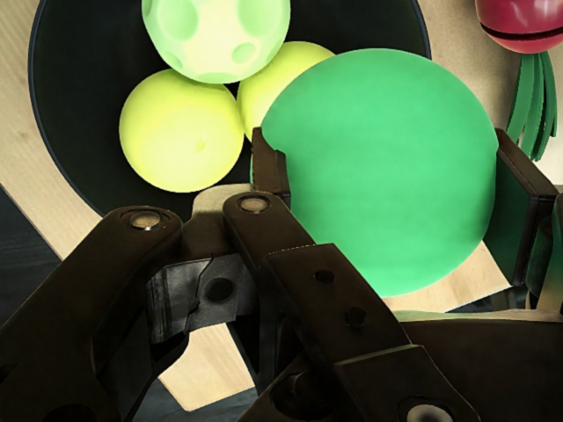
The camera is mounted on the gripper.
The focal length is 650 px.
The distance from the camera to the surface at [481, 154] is 14cm.
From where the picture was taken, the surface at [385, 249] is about 14cm away.
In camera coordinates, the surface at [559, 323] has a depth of 9cm.
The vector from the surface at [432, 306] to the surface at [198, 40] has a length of 25cm.
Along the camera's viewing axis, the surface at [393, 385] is 7cm out.
